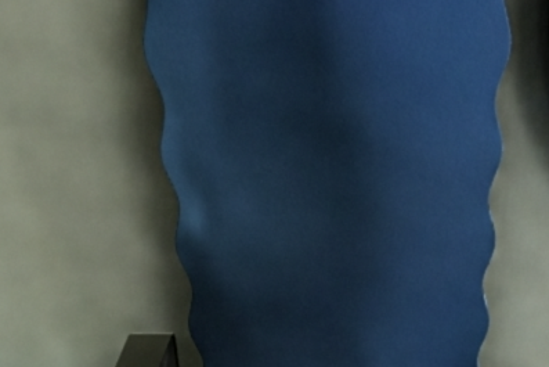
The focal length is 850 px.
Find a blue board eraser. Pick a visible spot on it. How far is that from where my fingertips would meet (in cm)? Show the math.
Where the fingertips would meet: at (383, 351), depth ≈ 15.7 cm
Blue board eraser: at (327, 299), depth ≈ 14.4 cm
Ahead = object depth − fingertip depth = 14.4 − 15.7 = -1.3 cm
Right of the fingertips ≈ -1.0 cm
Down from the fingertips ≈ -1.0 cm
Straight-line distance = √(ahead² + right² + down²) = √((-1.3)² + (-1.0)² + (-1.0)²) = 1.9 cm
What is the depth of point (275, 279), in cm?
14.2
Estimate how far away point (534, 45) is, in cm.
14.2
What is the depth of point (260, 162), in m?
0.130
